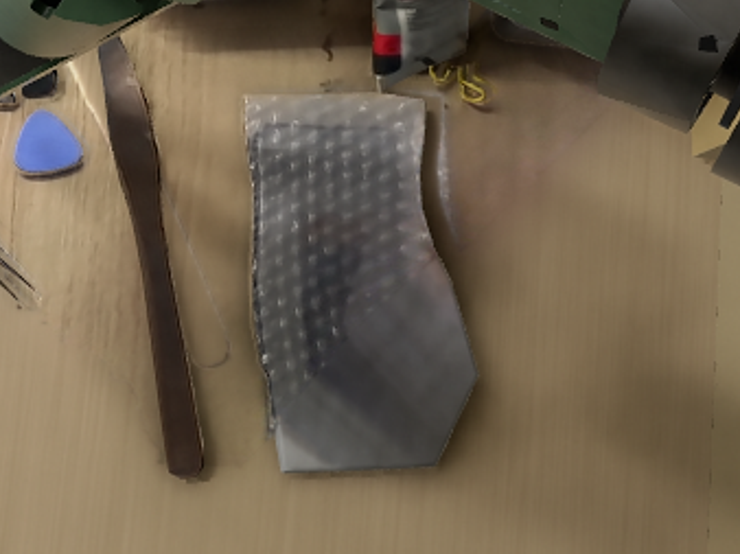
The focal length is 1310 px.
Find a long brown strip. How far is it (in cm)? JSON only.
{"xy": [158, 287], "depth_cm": 61.4}
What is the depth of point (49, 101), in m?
0.625
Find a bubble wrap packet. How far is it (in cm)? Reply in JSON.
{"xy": [357, 360], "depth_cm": 60.8}
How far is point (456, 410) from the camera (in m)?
0.615
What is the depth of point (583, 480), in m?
0.625
